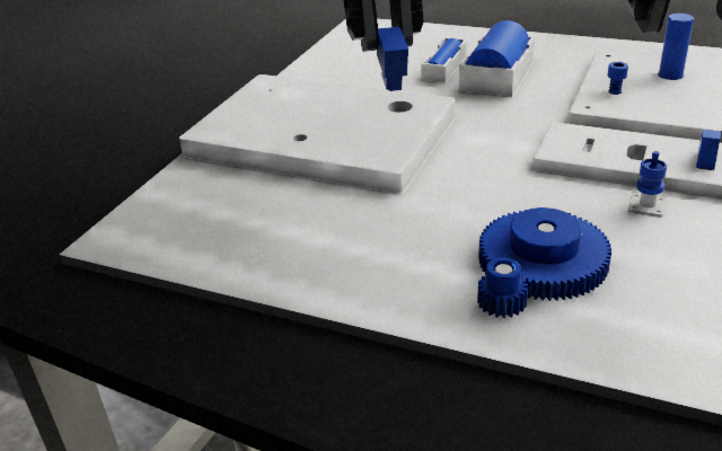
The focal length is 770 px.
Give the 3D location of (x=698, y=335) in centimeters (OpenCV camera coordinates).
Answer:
(14.5, 4.7, 33.0)

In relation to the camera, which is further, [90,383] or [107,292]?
[90,383]

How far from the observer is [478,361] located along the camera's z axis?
0.329m

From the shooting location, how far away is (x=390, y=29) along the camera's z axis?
0.392 m

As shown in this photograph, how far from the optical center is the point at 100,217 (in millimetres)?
449

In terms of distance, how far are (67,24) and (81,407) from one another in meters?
0.597

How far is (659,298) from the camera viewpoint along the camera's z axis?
13.83 inches

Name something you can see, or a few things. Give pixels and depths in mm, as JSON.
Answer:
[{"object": "small blue gear", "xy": [514, 293], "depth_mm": 344}, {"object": "small blue block", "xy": [390, 58], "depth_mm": 382}, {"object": "large blue gear", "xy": [582, 261], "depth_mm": 361}, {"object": "thick blue cylinder", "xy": [503, 43], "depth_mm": 536}]

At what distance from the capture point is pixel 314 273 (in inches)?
15.04

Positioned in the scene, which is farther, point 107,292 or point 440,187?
point 440,187

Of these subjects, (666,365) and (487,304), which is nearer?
(666,365)

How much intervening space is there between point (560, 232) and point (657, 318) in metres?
0.058

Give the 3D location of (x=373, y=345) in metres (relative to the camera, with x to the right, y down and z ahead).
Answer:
(0.006, 0.054, 0.346)

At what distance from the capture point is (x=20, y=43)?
70.7 centimetres

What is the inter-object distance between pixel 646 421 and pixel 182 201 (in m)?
0.276

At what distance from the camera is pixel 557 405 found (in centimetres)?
31.0

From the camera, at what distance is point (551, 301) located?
1.161ft

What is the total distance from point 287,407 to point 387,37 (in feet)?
0.619
